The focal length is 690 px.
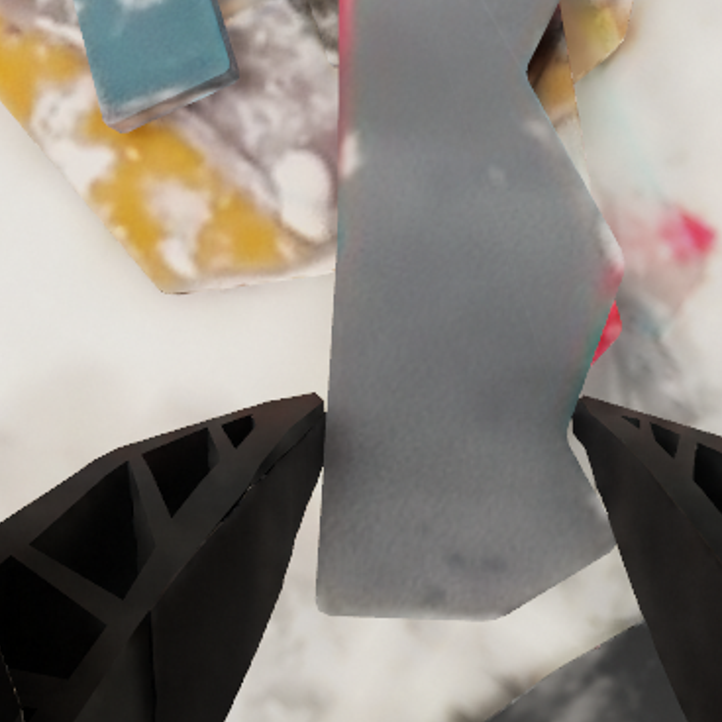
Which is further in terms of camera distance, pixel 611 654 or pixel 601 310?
pixel 611 654

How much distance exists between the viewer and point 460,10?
0.354ft

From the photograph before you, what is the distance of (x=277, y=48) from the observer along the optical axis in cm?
15.3

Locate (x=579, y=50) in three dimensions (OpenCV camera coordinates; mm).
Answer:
(51, -71, 143)

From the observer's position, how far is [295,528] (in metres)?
0.109

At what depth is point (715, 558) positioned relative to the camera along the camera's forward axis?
0.066 meters

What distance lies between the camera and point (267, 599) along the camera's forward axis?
9.4 cm

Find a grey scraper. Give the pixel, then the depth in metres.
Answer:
(507, 318), 0.116 metres

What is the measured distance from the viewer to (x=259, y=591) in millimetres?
91

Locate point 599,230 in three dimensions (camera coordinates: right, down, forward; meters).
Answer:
(0.042, -0.023, 0.113)

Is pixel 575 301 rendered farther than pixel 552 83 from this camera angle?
No

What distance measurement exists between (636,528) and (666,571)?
0.036 ft

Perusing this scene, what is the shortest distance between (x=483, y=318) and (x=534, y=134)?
0.033 meters

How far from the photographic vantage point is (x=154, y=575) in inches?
2.84

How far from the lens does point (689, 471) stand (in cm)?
8.4

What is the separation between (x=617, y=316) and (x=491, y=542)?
58mm
